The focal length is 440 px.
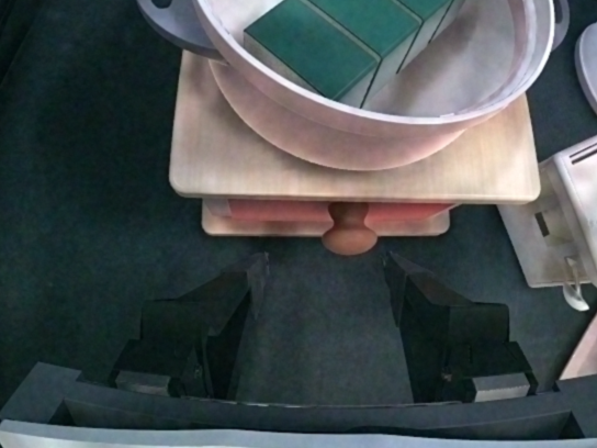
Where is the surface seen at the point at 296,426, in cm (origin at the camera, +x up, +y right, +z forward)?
(-4.3, -0.1, 8.7)

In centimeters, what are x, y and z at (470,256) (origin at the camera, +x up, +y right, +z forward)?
(-2.2, 11.2, 26.8)

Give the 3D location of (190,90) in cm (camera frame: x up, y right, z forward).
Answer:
(4.9, -4.1, 15.4)

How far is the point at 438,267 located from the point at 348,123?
18.8cm

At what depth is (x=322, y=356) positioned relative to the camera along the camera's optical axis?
0.249 metres

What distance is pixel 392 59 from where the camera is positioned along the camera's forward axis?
0.129m

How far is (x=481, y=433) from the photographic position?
83 mm

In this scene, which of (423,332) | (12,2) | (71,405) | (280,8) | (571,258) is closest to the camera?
(71,405)

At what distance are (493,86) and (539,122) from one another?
0.636 ft

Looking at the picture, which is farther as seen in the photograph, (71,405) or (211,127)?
(211,127)

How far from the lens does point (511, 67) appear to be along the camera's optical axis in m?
0.123

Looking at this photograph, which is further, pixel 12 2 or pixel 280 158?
pixel 12 2

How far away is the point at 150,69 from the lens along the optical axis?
26.7cm

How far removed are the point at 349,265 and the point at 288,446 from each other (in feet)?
0.642

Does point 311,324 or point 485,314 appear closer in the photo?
point 485,314

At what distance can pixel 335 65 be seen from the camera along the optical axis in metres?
0.116

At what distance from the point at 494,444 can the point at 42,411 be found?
0.098m

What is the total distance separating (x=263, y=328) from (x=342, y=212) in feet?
0.305

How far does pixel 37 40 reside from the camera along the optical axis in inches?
10.21

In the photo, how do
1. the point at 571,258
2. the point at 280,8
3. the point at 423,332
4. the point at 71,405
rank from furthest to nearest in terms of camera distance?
the point at 571,258 → the point at 423,332 → the point at 280,8 → the point at 71,405

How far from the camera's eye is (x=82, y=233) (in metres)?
0.246

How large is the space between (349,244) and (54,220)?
18.4 cm

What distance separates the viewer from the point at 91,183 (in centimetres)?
25.1
